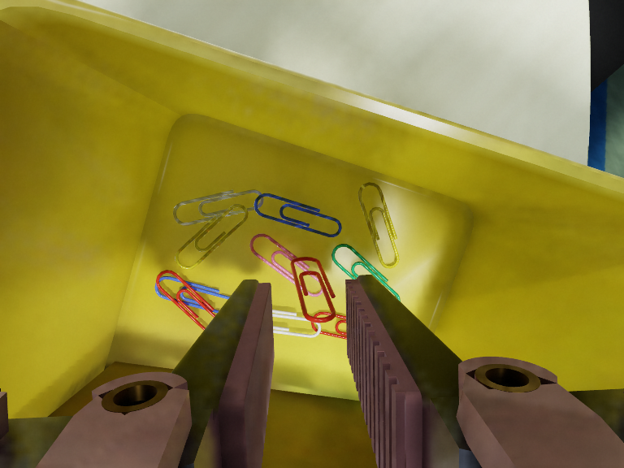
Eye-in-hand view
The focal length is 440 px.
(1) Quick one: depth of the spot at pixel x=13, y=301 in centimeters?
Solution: Estimated at 9.8 cm.
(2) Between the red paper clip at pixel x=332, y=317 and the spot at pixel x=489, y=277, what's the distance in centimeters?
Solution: Around 5.9 cm, point to point.
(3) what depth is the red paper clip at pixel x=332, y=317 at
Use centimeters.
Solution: Around 11.9 cm.
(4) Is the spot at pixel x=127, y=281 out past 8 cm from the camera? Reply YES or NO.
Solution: YES
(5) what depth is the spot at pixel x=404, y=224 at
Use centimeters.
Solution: 16.6 cm.
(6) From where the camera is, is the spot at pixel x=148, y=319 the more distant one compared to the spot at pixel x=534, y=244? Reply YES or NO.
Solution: YES
